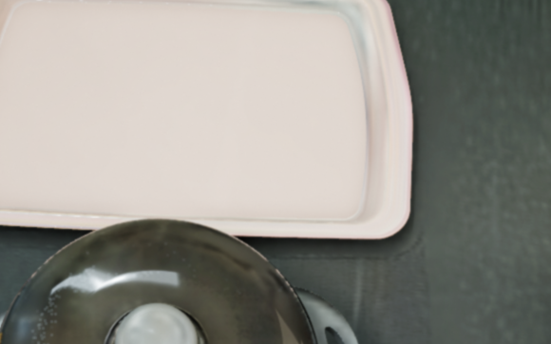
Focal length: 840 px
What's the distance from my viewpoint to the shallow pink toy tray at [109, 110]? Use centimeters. 40.8 centimetres
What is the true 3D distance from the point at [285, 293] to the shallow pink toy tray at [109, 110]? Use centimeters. 15.6 centimetres
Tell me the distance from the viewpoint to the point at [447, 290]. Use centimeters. 38.1 centimetres
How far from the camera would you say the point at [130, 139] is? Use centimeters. 40.1 centimetres
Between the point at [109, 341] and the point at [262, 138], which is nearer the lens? the point at [109, 341]
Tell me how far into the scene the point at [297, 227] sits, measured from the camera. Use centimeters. 37.6 centimetres
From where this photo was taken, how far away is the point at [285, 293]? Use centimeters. 30.0 centimetres
